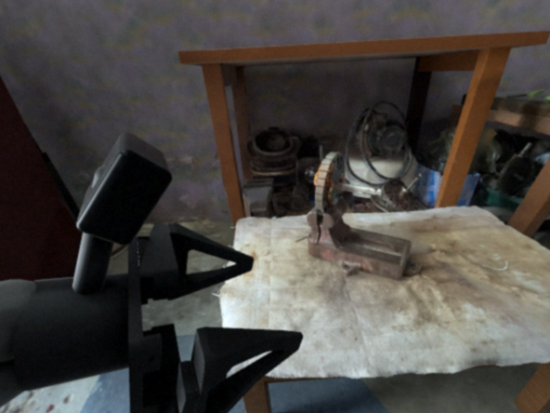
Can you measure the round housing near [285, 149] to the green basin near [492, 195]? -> 90.5 centimetres
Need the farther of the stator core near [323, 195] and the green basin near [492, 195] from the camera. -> the green basin
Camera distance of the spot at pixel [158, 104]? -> 133.8 centimetres
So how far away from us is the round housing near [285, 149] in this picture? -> 116.9 centimetres
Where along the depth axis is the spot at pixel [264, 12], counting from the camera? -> 117.3 centimetres
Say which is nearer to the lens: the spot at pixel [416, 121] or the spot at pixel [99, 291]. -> the spot at pixel [99, 291]
